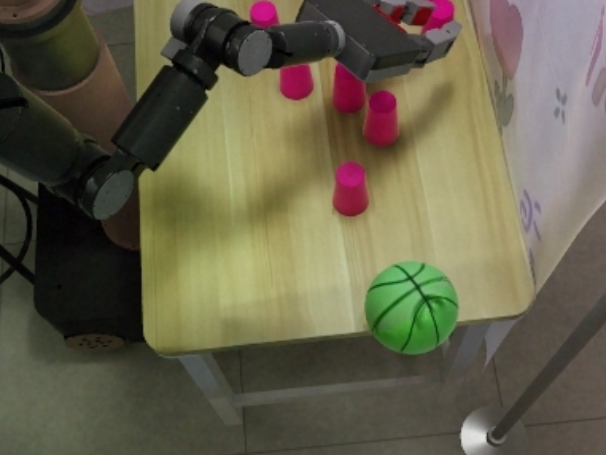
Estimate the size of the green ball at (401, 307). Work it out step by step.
True size ≈ 12.9 cm
Opposite edges: (364, 307), (458, 307)
Apparent size = 458 - 364 = 94 px
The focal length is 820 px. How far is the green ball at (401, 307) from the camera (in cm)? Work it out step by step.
Depth = focal length * true size / apparent size = 820 * 12.9 / 94 = 112.5 cm
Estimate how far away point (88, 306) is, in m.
1.81
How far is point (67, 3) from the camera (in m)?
1.19
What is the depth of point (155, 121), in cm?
95.9
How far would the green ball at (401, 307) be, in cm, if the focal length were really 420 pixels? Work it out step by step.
Depth = focal length * true size / apparent size = 420 * 12.9 / 94 = 57.6 cm
